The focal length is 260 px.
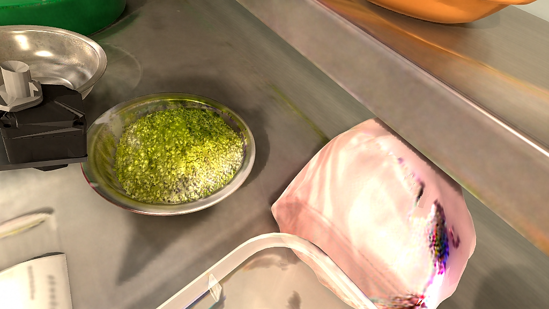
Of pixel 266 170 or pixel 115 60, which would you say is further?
pixel 115 60

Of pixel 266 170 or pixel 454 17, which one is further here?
pixel 266 170

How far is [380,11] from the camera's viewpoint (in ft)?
0.665

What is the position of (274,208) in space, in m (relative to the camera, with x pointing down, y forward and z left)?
(0.062, 0.303, 0.000)

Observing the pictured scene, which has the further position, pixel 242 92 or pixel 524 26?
pixel 242 92

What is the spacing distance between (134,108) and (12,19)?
247mm

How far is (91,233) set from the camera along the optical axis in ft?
0.855

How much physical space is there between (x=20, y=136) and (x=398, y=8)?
0.780 ft

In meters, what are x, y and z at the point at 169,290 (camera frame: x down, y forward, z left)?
(0.126, 0.243, 0.097)

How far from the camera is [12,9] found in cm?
36.8

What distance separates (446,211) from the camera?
21.9 centimetres

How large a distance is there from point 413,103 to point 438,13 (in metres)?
0.089

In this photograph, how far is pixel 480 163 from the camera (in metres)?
0.142

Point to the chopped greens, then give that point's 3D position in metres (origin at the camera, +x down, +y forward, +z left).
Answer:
[164,142], at (-0.013, 0.281, 0.118)

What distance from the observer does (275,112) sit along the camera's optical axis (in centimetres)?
44.5

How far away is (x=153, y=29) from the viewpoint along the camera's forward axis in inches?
21.09

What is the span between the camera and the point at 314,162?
0.268 m

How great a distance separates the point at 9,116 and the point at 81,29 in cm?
47.9
